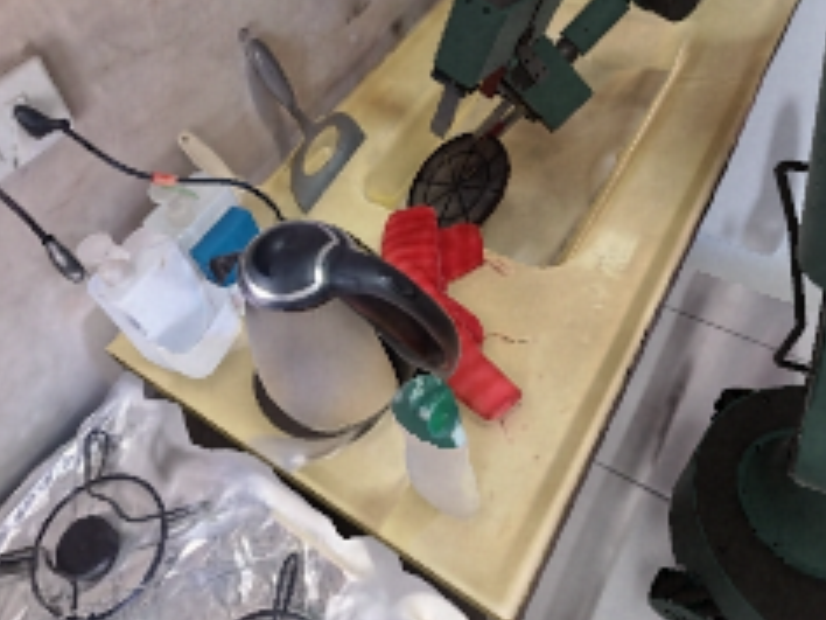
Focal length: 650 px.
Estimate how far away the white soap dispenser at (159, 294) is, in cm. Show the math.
Real size ≈ 9.6 cm
Edges: (122, 329), (192, 264)
Size in pixels = sqrt((192 - 122)^2 + (329 - 264)^2) = 96 px
Depth = focal length * real size / size in pixels = 650 * 9.6 / 96 = 65.0 cm
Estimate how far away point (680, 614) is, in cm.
116.6
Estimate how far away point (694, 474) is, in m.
1.157
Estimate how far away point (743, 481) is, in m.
1.129
